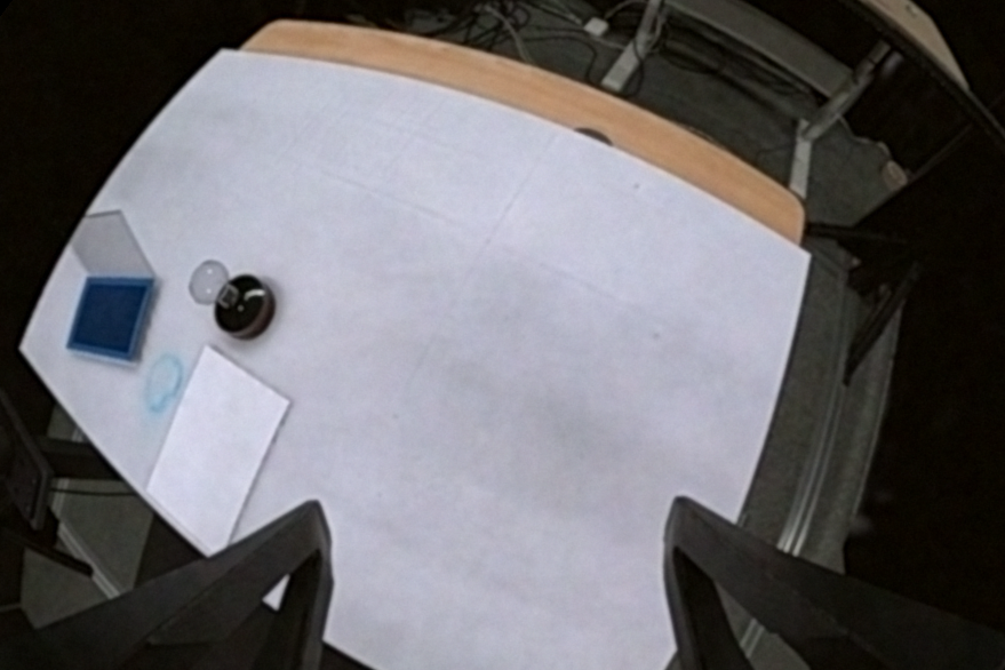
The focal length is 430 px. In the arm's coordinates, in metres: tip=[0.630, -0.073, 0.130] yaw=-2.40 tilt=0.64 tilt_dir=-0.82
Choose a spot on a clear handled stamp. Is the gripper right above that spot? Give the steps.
Clear handled stamp: at (237, 305)
Going straight down, the gripper lands at: (496, 486)
Error right in the image ≈ -0.205 m
Error up in the image ≈ 0.132 m
Image right, in the arm's axes = (cos(yaw), sin(yaw)) = (cos(-2.40), sin(-2.40)) = (-0.737, -0.675)
Image up, in the arm's axes = (-sin(yaw), cos(yaw)) = (0.675, -0.737)
Move = error right * image right + error up * image up = -0.205 * (-0.737, -0.675) + 0.132 * (0.675, -0.737) = (0.240, 0.041) m
New position = tip + move = (0.630, -0.073) + (0.240, 0.041) = (0.870, -0.032) m
Length of the move = sqrt(0.240^2 + 0.041^2) = 0.243 m
Lined up (within 0.02 m)? 0.243 >= 0.02, so no
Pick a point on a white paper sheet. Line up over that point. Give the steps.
White paper sheet: at (226, 447)
Going straight down, the gripper lands at: (496, 486)
Error right in the image ≈ -0.220 m
Error up in the image ≈ 0.021 m
Image right, in the arm's axes = (cos(yaw), sin(yaw)) = (cos(-2.40), sin(-2.40)) = (-0.737, -0.675)
Image up, in the arm's axes = (-sin(yaw), cos(yaw)) = (0.675, -0.737)
Move = error right * image right + error up * image up = -0.220 * (-0.737, -0.675) + 0.021 * (0.675, -0.737) = (0.176, 0.133) m
New position = tip + move = (0.630, -0.073) + (0.176, 0.133) = (0.806, 0.060) m
Length of the move = sqrt(0.176^2 + 0.133^2) = 0.221 m
Lined up before moving (within 0.02 m)? 0.221 >= 0.02, so no
